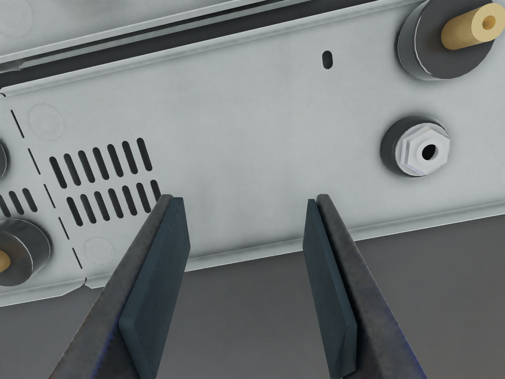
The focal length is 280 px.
What is the separation between the fingertips and the black collar at <413, 137>?
Roughly 8.3 cm

What is the separation between the fingertips and the black cylinder at <449, 33>?
Roughly 10.1 cm

Pixel <152, 96>: nearer than 17 cm to the end effector's fingertips?
Yep

